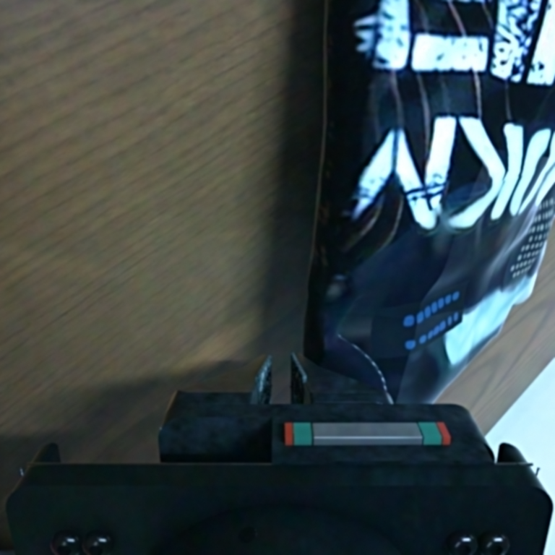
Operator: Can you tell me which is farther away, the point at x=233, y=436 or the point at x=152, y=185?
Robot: The point at x=152, y=185
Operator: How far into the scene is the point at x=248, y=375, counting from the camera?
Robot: About 6.0 inches
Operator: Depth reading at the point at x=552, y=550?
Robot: About 17.8 inches
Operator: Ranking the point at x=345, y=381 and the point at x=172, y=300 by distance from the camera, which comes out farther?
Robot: The point at x=172, y=300
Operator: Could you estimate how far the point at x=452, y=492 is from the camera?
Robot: About 3.9 inches
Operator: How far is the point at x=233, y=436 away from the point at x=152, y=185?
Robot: About 3.7 inches
